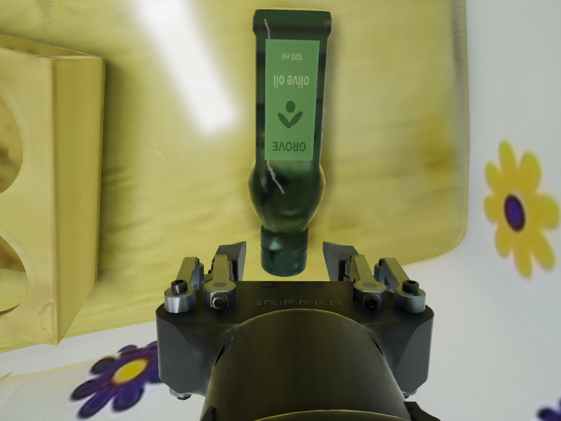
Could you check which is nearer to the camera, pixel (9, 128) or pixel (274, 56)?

pixel (274, 56)

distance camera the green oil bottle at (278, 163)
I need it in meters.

0.196 meters

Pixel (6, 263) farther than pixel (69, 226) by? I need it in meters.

0.056 meters

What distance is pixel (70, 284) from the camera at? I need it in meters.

0.222 meters

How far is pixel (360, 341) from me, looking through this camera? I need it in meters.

0.086 meters

